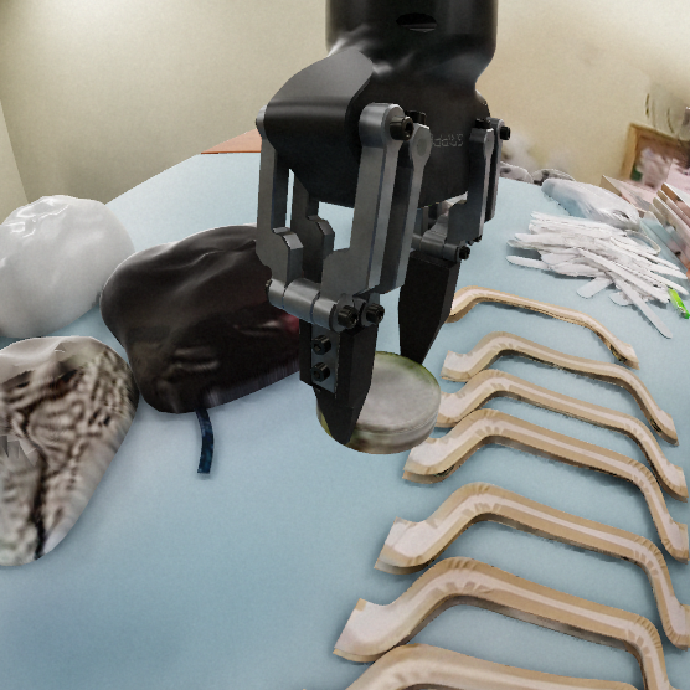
Q1. How far from the bent tan strip located at <510, 430> is the surface at <420, 329>?
A1. 19.6 cm

Q2. What's the distance from my viewpoint to the bent tan strip located at <510, 430>?
A2. 31.7 cm

Q3. Straight-line distance, the surface at <473, 565> to the surface at <289, 134>?
A3. 25.8 cm

Q4. How much greater is the camera distance to the surface at <370, 425> than to the surface at <289, 134>?
A4. 6.7 cm

Q5. Is the surface at <125, 304> at less than 85 cm from the camera? Answer yes or no.
A5. yes

Q6. What is the range offset of the surface at <473, 565> behind the surface at <400, 392>?
A6. 6.3 cm

